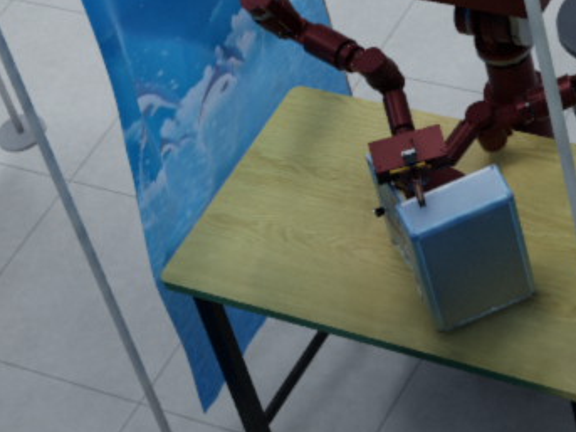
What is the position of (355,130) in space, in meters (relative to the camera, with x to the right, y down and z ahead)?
(0.144, -0.184, 4.989)

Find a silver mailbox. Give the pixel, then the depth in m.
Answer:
(464, 226), 4.362 m

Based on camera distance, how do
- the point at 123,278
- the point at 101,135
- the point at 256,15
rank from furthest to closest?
1. the point at 101,135
2. the point at 123,278
3. the point at 256,15

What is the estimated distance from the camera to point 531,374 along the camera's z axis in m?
4.41

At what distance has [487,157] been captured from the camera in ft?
15.87

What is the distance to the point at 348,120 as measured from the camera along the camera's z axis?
501.5 cm

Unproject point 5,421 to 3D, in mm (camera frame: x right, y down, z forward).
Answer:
(-687, 499, 5660)

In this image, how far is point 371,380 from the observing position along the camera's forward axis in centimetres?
547.7

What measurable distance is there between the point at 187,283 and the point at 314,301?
11.39 inches

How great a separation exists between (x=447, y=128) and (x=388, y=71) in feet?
1.58

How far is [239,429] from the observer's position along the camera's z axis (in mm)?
5468

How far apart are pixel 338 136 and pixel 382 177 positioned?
1.891ft

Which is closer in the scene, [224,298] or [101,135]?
[224,298]

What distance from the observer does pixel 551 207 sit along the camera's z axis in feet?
15.41

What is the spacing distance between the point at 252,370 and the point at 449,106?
37.58 inches

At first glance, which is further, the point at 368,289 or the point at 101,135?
the point at 101,135

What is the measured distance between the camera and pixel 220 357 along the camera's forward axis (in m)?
5.01

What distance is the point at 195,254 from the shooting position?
4840 millimetres
